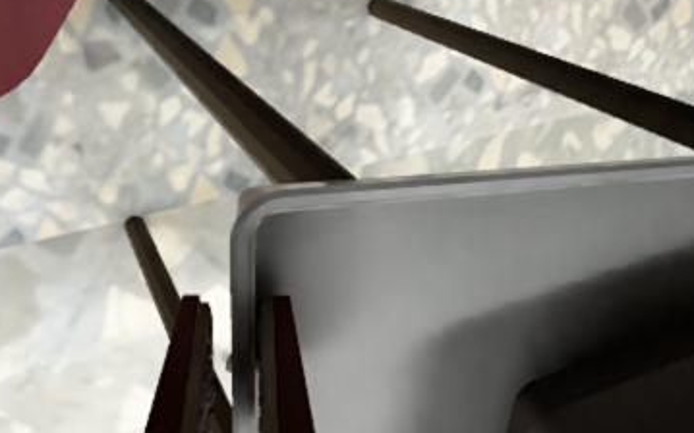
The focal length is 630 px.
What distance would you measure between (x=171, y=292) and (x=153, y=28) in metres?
0.272

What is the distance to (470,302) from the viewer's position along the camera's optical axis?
0.163 meters

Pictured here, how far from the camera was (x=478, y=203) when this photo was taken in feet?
0.485

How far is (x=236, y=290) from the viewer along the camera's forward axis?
0.112 m

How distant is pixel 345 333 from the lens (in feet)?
0.486

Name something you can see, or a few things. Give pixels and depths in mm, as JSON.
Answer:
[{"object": "small grey-topped stand", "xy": [679, 130], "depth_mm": 440}]

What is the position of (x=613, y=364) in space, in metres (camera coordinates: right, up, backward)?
(0.075, -0.042, -0.197)

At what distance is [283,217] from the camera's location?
0.125 metres

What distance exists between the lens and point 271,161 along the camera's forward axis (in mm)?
270

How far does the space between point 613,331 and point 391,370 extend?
75 mm

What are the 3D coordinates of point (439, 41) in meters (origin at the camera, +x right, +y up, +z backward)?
(0.089, 0.179, -0.656)

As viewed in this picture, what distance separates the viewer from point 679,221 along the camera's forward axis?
186mm

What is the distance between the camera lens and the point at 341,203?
114 mm

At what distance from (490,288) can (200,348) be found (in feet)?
0.261
